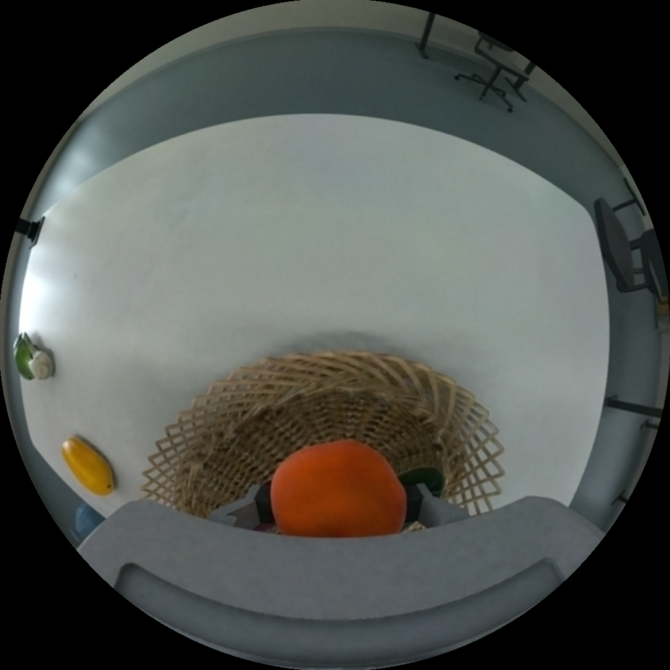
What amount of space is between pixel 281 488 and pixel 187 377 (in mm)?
132

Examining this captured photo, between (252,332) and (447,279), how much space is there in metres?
0.16

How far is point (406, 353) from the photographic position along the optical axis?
17.1cm

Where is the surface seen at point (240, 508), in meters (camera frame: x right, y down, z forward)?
(-0.047, 0.085, 0.085)

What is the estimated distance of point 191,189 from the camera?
17.4cm

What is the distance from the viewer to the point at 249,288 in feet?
0.56

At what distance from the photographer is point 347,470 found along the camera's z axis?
9.2cm

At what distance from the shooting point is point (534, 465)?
169 mm

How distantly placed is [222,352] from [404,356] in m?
0.14

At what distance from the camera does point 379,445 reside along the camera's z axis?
0.17 m

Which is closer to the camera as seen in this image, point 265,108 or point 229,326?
point 229,326

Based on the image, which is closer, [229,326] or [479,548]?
[479,548]

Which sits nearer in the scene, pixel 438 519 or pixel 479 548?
pixel 479 548

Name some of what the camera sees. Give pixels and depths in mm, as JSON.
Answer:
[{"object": "brown wicker basket", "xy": [252, 428], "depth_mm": 151}, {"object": "yellow papaya", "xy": [106, 464], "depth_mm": 157}]

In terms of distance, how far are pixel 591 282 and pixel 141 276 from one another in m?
0.56

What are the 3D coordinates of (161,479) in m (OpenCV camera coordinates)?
(-0.188, 0.157, 0.166)

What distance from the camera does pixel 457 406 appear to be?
134 millimetres

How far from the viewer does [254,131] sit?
17.6cm
